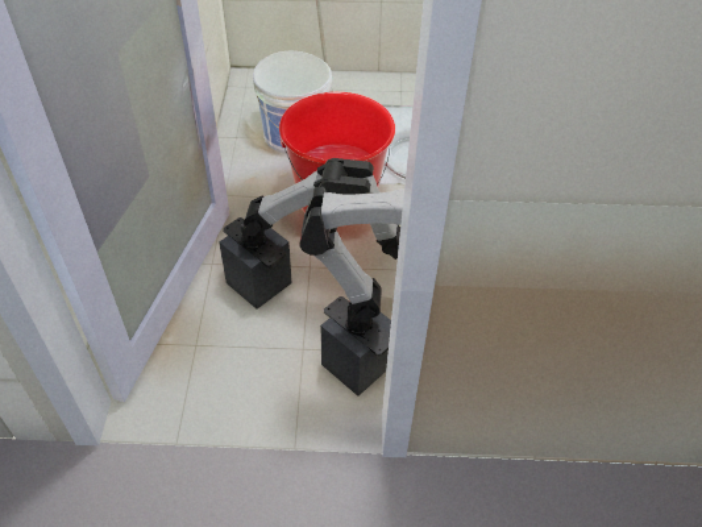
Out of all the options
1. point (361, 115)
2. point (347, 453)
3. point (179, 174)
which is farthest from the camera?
point (361, 115)

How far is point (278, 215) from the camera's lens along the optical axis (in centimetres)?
191.9

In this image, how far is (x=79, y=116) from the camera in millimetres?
1445

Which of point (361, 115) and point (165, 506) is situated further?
point (361, 115)

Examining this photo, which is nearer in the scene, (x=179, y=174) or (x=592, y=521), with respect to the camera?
(x=592, y=521)

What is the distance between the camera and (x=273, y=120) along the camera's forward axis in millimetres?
2471

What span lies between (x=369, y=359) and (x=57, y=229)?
819 millimetres

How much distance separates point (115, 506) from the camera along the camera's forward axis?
1.740 m

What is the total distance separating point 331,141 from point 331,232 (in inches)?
33.35

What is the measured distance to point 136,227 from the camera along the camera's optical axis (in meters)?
1.787

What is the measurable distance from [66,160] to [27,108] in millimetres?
185

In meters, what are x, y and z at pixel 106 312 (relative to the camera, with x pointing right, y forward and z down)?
(-0.577, 1.706, 0.116)

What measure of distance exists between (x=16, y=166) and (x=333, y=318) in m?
0.867

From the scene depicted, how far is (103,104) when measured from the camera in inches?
59.82

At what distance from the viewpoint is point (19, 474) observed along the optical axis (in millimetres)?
1786

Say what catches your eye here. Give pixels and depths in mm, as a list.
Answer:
- bathroom door (112, 100): 1551 mm

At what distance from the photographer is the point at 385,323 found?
1.877 metres

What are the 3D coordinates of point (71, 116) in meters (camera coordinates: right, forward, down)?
(-0.548, 1.418, -0.288)
